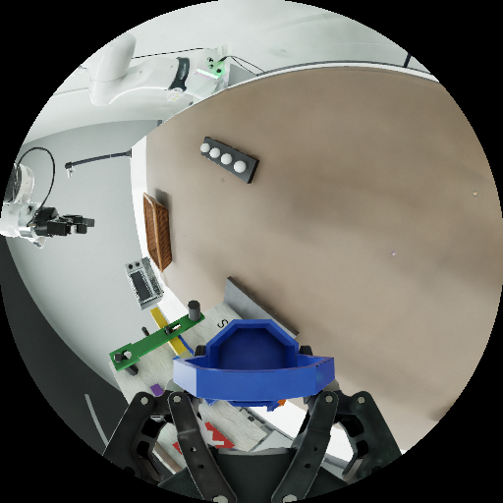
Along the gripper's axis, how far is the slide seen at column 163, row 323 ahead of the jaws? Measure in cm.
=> Approx. 14.3 centimeters.
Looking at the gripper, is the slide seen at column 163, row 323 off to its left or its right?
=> The slide seen at column 163, row 323? left.
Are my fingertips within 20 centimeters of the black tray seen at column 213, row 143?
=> nope
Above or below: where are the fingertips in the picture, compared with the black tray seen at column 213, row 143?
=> In the picture, the fingertips are below the black tray seen at column 213, row 143.
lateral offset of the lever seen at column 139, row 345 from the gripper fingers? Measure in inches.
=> For the lever seen at column 139, row 345: 7.6 inches to the left.
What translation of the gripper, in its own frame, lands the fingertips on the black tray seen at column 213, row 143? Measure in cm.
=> In the gripper's frame, the offset from the fingertips to the black tray seen at column 213, row 143 is 7.7 centimeters to the left, 19.6 centimeters up and 27.6 centimeters forward.
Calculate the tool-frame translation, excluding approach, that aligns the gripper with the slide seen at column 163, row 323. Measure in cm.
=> The sideways and vertical offset from the gripper's axis to the slide seen at column 163, row 323 is 17.5 centimeters to the left and 13.5 centimeters down.
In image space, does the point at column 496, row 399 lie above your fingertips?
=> Nope.
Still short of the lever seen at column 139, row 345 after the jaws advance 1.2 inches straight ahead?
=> yep
